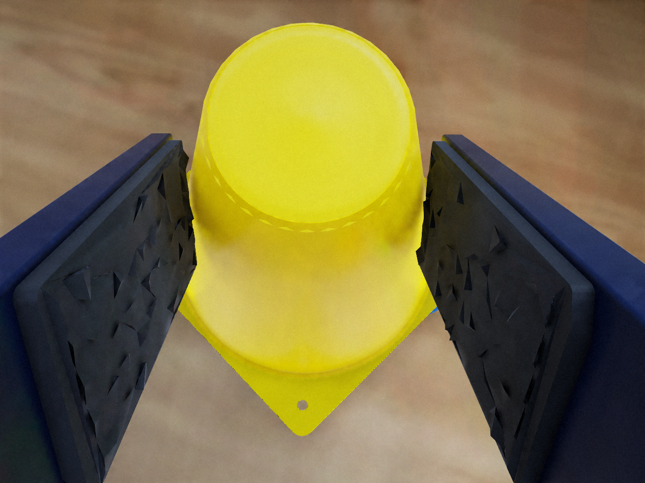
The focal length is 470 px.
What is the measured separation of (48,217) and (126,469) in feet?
0.92

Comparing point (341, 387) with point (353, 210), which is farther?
point (341, 387)

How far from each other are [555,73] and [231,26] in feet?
0.69

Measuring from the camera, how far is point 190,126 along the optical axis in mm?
297

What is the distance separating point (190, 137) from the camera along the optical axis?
0.30m

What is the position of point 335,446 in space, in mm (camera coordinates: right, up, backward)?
(8, -122, -282)

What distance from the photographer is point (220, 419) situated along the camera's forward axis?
282 mm

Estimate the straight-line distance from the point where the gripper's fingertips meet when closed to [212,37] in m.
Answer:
0.26

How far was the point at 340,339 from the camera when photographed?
5.47 inches

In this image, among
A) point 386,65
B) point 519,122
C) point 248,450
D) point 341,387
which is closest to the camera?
point 386,65

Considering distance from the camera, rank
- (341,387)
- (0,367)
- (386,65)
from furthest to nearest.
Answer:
(341,387)
(386,65)
(0,367)

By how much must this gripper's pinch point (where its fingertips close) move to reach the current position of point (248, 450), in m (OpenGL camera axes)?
(-0.041, -0.130, -0.191)

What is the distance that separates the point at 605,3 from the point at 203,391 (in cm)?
35.6

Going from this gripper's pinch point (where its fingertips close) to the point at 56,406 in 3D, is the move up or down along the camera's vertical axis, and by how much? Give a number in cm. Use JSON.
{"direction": "down", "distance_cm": 2.2}

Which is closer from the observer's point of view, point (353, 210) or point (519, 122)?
point (353, 210)

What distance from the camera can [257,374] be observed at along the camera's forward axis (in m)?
0.22

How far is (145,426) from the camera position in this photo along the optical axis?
280 millimetres

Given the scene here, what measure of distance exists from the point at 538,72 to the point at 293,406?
0.836 ft

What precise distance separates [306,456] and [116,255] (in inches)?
10.24

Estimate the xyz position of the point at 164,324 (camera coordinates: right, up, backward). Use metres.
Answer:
(-0.024, -0.012, -0.071)

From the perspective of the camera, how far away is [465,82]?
0.30 metres

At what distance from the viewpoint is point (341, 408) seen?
28.4 cm

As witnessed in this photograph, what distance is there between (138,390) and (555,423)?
49mm

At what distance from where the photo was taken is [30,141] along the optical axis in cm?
29.4

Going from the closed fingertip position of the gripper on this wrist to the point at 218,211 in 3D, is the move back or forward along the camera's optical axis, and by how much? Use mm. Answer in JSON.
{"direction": "back", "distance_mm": 24}

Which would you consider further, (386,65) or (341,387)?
(341,387)

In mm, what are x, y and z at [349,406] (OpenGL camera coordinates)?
(16, -99, -284)
